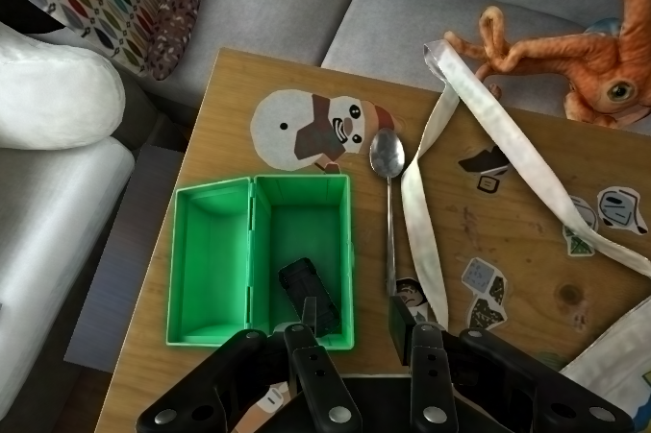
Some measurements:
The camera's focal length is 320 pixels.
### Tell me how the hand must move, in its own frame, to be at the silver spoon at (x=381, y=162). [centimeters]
right: 4.2 cm, up: 8.5 cm, forward: 16.6 cm

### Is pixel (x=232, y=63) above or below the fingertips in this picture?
above

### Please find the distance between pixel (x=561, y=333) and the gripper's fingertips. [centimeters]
23.7 cm

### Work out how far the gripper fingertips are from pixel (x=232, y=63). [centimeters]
30.8 cm

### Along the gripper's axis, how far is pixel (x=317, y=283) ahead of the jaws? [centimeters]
8.8 cm

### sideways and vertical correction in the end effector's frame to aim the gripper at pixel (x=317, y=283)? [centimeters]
left: 2.1 cm, down: 1.6 cm

